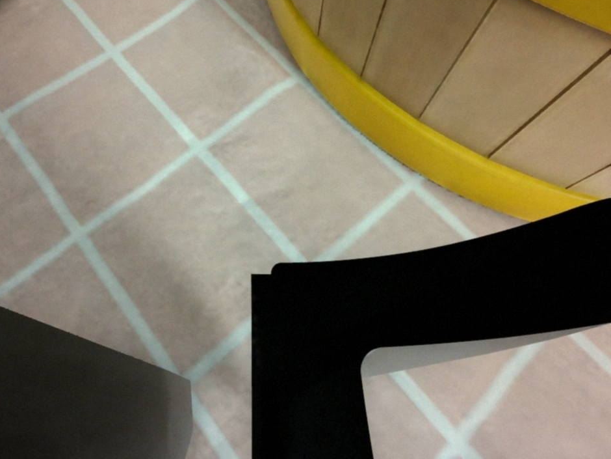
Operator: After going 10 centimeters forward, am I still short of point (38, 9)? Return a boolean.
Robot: False
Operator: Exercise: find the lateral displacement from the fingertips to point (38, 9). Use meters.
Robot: Left: 0.072 meters
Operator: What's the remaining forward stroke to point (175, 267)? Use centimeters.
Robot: ~2.5 centimeters
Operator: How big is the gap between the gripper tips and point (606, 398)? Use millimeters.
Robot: ~86 millimeters
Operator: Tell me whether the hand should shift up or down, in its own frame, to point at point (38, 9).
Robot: Up
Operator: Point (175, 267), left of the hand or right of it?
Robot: Left
